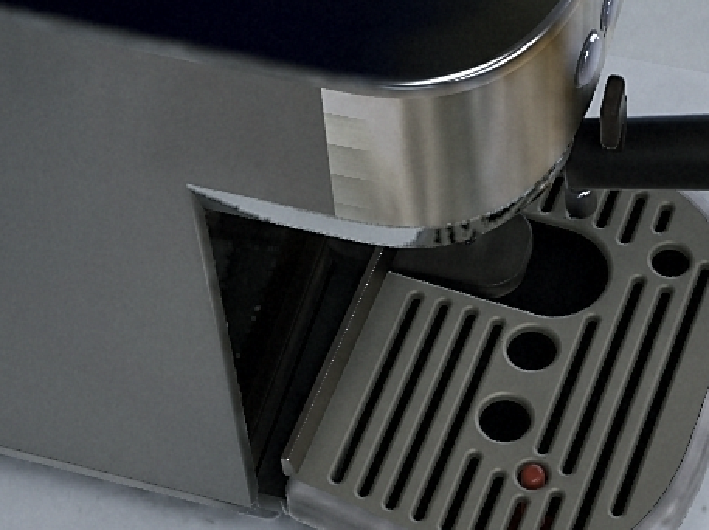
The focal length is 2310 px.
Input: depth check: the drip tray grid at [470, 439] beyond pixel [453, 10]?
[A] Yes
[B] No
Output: A
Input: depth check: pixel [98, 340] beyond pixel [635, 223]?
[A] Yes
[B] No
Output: B
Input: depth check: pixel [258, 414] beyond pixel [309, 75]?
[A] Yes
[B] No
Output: A
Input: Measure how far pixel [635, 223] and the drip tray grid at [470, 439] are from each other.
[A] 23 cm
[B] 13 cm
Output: B
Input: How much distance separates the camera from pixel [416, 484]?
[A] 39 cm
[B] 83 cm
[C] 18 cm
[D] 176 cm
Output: B
